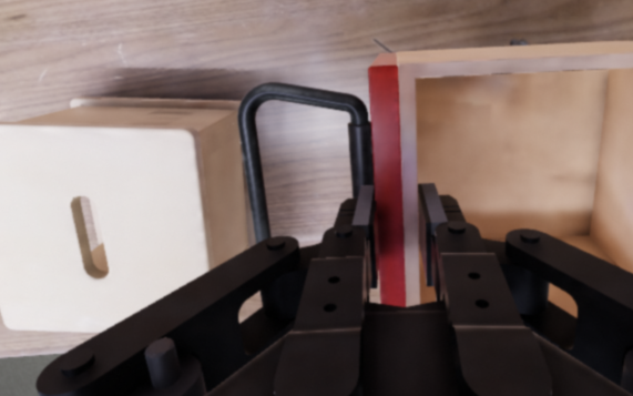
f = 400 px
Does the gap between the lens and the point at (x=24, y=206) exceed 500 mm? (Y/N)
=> N.
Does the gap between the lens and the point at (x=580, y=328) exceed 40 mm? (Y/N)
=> Y.
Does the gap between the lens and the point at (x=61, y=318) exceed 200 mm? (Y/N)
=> Y.
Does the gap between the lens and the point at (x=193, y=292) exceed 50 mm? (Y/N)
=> Y.
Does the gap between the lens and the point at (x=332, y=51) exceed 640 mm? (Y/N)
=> N.
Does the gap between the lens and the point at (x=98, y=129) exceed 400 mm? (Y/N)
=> N.
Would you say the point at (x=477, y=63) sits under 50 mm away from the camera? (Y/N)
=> N.
